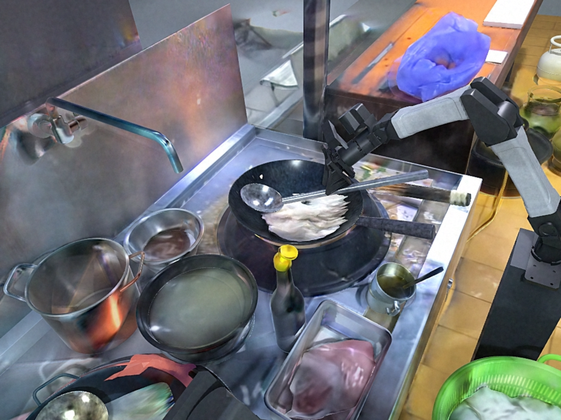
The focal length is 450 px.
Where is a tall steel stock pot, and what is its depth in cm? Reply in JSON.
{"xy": [73, 296], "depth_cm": 114.6}
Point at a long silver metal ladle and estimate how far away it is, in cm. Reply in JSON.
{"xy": [268, 203], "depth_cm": 128.7}
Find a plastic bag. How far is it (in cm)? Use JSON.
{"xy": [438, 71], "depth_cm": 146.4}
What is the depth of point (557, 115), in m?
2.529
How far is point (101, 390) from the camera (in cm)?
90.2
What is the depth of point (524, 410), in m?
0.970
